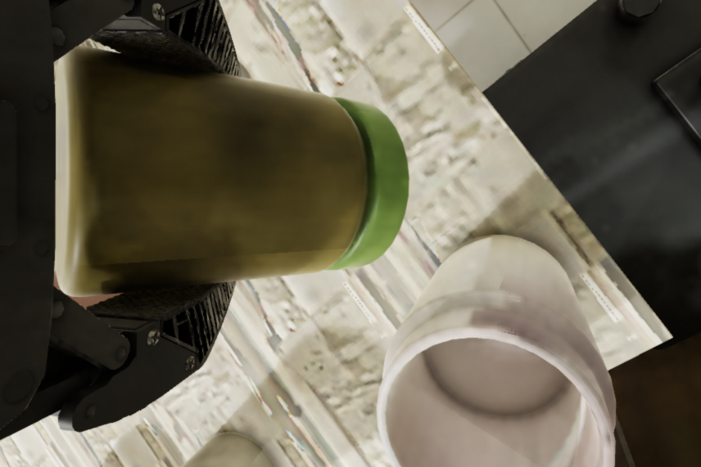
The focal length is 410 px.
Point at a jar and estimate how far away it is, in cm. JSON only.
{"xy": [243, 151], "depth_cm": 13.1}
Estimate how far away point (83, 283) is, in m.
0.117
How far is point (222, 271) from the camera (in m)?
0.144
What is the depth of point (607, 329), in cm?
28.6
